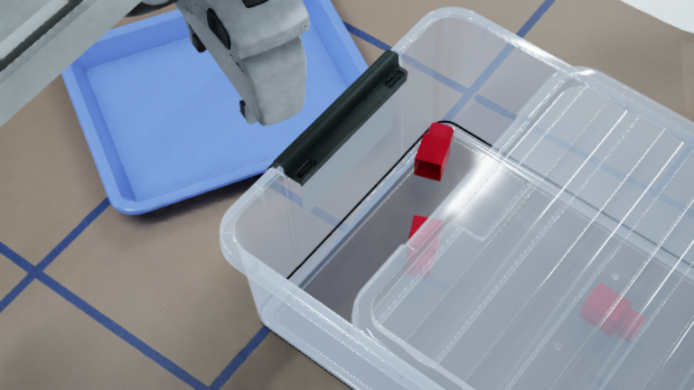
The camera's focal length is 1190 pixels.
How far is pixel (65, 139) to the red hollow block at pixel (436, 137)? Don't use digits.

forty-three centimetres

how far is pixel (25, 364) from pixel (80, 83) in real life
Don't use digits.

thirty-five centimetres

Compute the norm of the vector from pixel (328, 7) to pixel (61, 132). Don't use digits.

thirty-five centimetres

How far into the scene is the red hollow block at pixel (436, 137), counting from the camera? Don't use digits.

one hundred thirty-three centimetres

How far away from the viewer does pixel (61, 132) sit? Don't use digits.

one hundred thirty-eight centimetres

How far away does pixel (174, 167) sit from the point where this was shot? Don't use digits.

one hundred thirty-five centimetres

